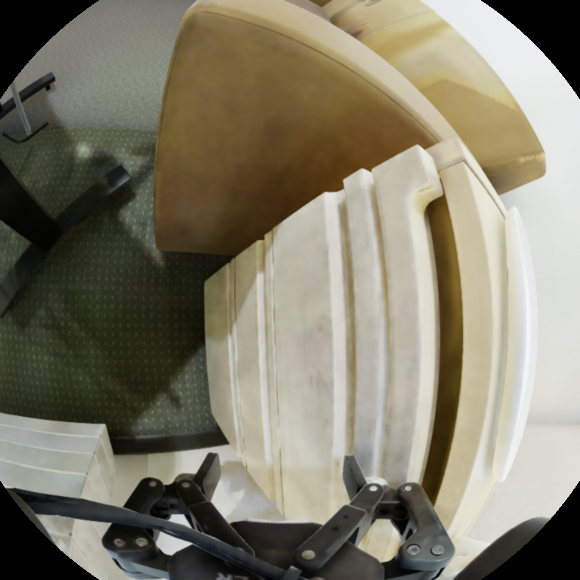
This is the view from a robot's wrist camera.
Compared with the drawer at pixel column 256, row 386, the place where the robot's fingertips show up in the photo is lower.
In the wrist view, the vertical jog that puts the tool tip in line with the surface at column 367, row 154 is 11 in up.
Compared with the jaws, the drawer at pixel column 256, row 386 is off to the left.
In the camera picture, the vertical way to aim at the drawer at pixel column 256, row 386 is up.
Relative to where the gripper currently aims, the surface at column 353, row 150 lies 3 in to the right and 11 in up.
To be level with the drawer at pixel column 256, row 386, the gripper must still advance 6 in.
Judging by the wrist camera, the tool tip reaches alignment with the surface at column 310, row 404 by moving up.
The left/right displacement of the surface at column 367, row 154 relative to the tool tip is 4 in to the right.
